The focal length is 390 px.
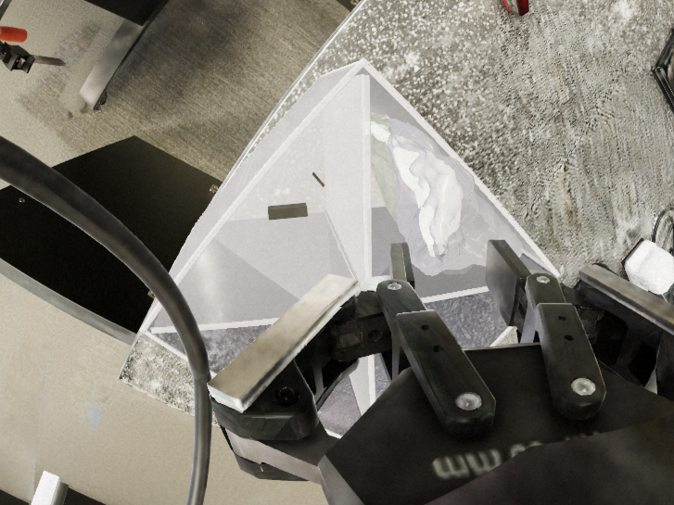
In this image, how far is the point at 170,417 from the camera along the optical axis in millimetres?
1456

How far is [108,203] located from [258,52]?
2.185 feet

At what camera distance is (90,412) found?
140.0 cm

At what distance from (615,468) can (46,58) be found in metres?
0.688

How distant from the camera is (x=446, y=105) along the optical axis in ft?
0.963

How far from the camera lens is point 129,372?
347 mm

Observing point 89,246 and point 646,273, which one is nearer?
point 646,273

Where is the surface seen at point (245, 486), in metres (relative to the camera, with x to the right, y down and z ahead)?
(-0.483, 1.160, 1.692)

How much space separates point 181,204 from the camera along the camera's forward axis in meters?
0.742

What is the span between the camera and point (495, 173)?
1.063 feet

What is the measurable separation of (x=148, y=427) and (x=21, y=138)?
1223 mm

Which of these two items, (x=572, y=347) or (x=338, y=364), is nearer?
(x=572, y=347)

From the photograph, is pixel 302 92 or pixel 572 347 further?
pixel 302 92

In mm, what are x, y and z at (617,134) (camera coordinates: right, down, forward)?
(298, -121, 328)

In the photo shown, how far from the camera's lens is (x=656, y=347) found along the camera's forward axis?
8.5 centimetres

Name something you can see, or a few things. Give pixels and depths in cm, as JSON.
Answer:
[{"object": "small red clip", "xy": [514, 1], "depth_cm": 24.9}]

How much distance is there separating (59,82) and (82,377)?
1.101 meters

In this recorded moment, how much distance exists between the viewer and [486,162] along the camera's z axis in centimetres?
31.8
